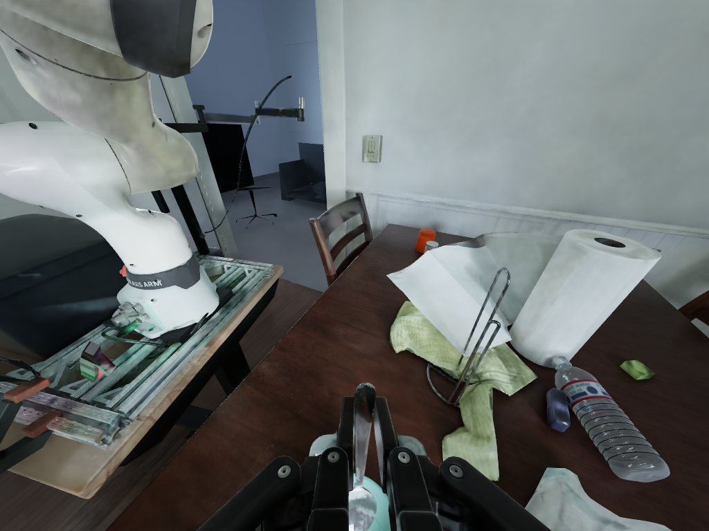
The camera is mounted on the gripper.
Of the wire utensil located at 479,342 and the chair located at 319,231, the one sitting further away is the chair.
The spot at 593,477 has a depth from the camera of 33.7 centimeters.
The depth of the clear plastic bottle located at 610,420 is 35.0 centimeters.
The depth of the small rounded block located at 557,404 is 39.4 centimeters.
Checking the small green block located at 631,366 against the spot at 365,3, the farther from the camera turns out to be the spot at 365,3.
Weighing the spot at 698,520 against the spot at 62,292 for camera distance, the nearer is the spot at 698,520.
The camera sees the spot at 374,169 at a depth of 110.9 centimeters.
In the depth comparison of the spot at 433,106 and the spot at 26,476, the closer one is the spot at 26,476.
